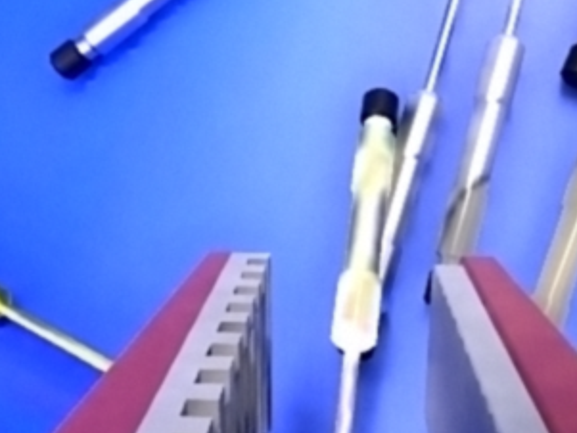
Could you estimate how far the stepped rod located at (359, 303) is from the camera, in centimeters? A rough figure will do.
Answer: About 9 centimeters from the camera.
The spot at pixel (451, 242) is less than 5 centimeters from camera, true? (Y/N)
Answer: N.
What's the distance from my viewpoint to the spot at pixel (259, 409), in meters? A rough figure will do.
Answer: It's 0.06 meters away.
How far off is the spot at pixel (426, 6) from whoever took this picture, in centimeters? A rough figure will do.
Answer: Depth: 11 centimeters.
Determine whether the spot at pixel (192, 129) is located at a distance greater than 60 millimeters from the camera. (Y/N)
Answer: Y.
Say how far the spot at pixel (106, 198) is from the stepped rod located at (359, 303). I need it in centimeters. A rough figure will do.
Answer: Roughly 6 centimeters in a straight line.
